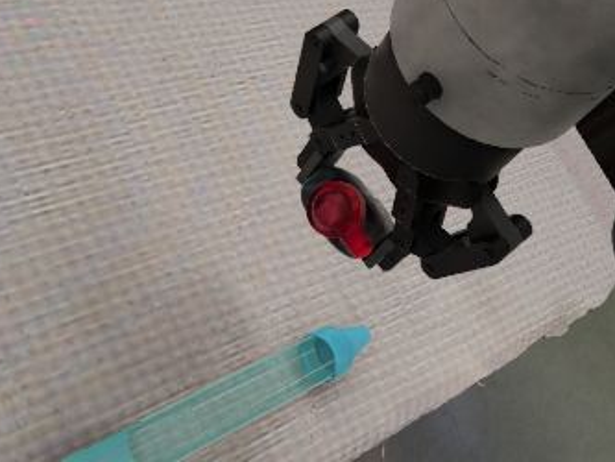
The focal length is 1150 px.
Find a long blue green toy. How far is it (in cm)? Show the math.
Pixel: (237, 396)
Opposite edges: (207, 386), (230, 432)
Size in the image = sqrt((230 - 207)^2 + (432 - 386)^2) = 51 px
Real size ≈ 2.7 cm
Distance = focal length * real size / size in the image = 1150 * 2.7 / 51 = 60.9 cm
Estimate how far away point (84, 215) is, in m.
0.664
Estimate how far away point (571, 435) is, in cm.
198.3
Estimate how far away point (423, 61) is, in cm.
42.0
